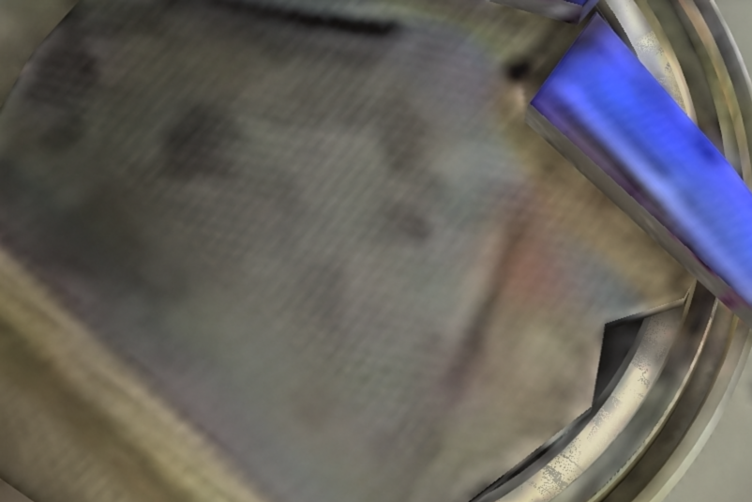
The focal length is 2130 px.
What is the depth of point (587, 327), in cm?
32.3
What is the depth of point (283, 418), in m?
0.314
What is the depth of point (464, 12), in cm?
34.2
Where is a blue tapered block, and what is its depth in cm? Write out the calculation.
Pixel: (662, 171)
Endpoints: (643, 230), (717, 149)
Size in the image = √((717 - 643)² + (230 - 149)²) = 110 px
Real size ≈ 1.7 cm
Depth = focal length · real size / size in the image = 2130 · 1.7 / 110 = 32.9 cm
